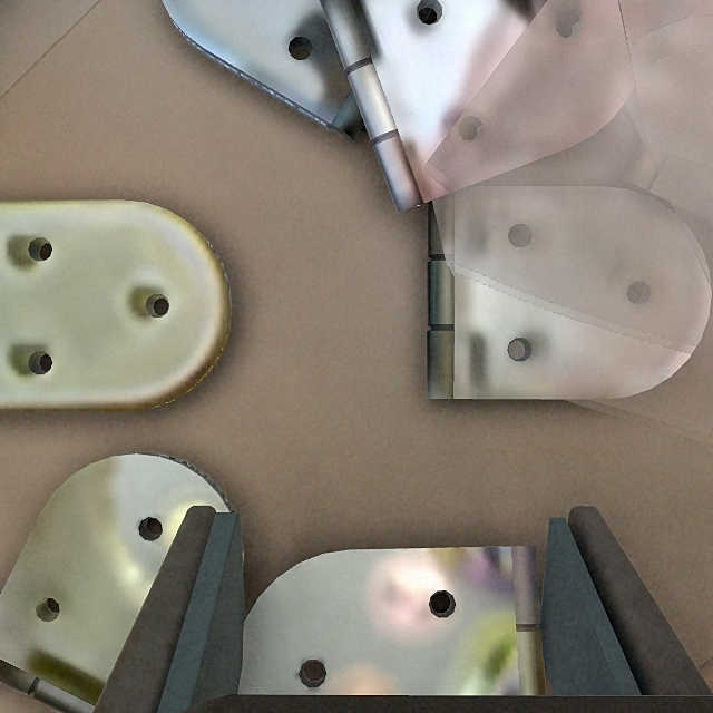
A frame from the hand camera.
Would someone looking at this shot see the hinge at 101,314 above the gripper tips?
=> Yes.
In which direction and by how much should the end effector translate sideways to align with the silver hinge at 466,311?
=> 1.2 centimeters right.
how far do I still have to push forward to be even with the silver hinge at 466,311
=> Approx. 2.5 centimeters.
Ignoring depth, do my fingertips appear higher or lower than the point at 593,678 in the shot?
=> Higher.
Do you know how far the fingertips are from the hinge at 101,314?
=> Approx. 5.9 centimeters.
